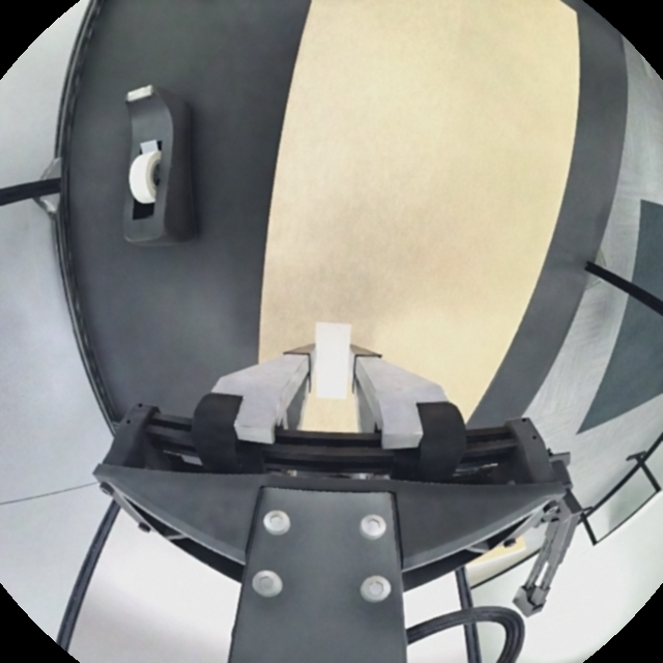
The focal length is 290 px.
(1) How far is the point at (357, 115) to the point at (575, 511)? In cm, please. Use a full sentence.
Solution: A string stretched from the point at (357, 115) to the point at (575, 511) would measure 69.2 cm.
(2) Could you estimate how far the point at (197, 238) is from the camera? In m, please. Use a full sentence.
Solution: The z-distance from the camera to the point at (197, 238) is 0.279 m.
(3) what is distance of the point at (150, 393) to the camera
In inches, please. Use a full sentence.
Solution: In this image, the depth of the point at (150, 393) is roughly 15.4 in.
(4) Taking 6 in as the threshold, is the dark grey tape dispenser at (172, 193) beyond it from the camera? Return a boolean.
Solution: true
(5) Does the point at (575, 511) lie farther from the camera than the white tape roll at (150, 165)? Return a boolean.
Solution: true
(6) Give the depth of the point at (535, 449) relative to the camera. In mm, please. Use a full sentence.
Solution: The range from the camera to the point at (535, 449) is 73 mm.
